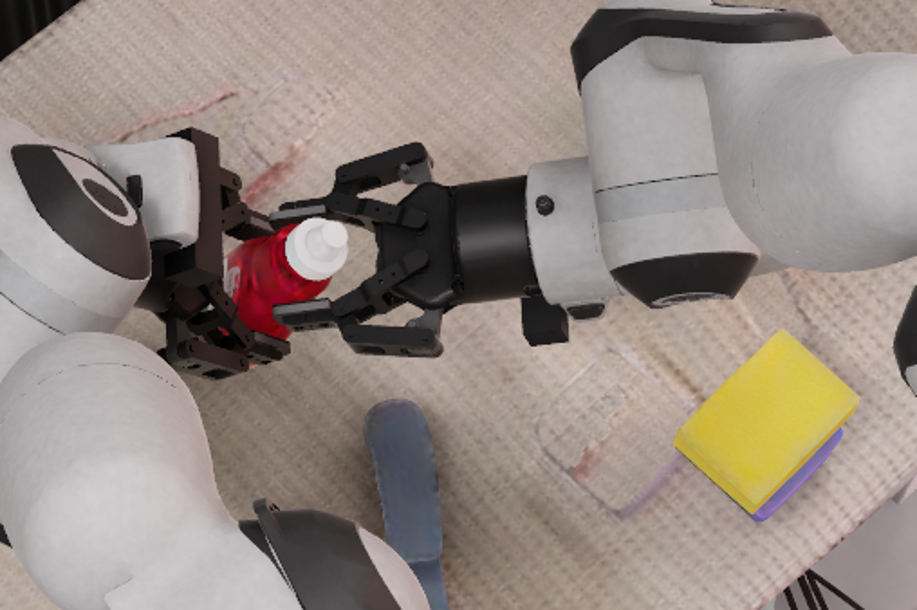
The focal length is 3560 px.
What's your best estimate of how long the yellow sponge block at (x=791, y=415) is?
=> Around 0.3 ft long.
How far off is the yellow sponge block at (x=791, y=415) from whoever took this picture?
=> The yellow sponge block at (x=791, y=415) sits about 7.4 ft away.
